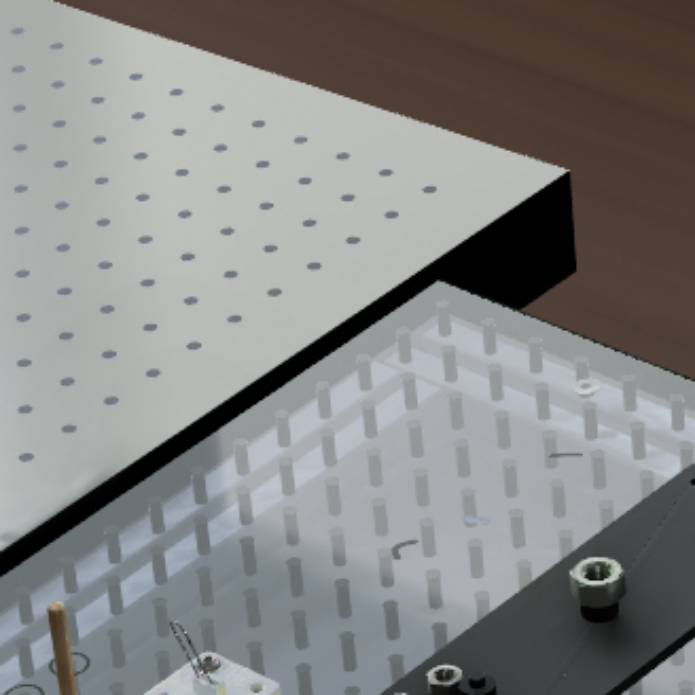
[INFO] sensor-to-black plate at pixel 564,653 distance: 2.0 m
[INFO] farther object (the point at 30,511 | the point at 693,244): The point at 693,244
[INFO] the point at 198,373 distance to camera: 2.2 m
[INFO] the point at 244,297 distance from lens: 2.2 m
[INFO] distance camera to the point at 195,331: 2.2 m
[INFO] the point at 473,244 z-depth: 2.3 m
